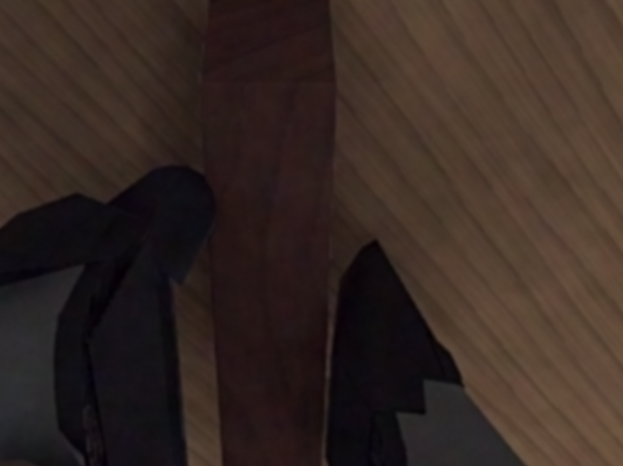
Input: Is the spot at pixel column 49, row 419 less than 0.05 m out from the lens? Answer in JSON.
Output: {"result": false}
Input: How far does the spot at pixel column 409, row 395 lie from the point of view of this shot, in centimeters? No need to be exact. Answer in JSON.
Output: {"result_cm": 11}
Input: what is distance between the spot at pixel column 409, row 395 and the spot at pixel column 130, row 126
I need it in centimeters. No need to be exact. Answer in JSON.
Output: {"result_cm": 5}
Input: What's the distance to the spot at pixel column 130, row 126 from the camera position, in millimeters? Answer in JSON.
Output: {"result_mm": 128}
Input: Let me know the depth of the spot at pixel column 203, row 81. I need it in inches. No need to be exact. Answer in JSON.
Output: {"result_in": 4}
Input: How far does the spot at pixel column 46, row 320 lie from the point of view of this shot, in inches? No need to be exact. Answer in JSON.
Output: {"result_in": 4}
